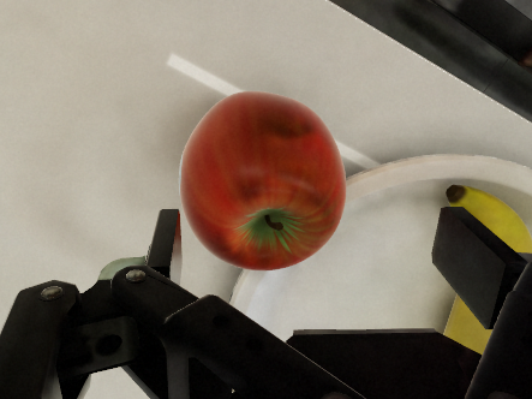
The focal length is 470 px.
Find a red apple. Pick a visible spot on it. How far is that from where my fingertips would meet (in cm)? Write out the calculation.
Where the fingertips would meet: at (300, 217), depth ~ 17.1 cm
Red apple: at (284, 201), depth ~ 17.2 cm
Ahead = object depth - fingertip depth = 17.2 - 17.1 = 0.1 cm
Right of the fingertips ~ -0.6 cm
Down from the fingertips ~ -0.6 cm
Straight-line distance = sqrt(ahead**2 + right**2 + down**2) = sqrt(0.1**2 + (-0.6)**2 + (-0.6)**2) = 0.9 cm
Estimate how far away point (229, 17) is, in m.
0.220
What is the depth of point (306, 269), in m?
0.272
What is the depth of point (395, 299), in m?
0.283
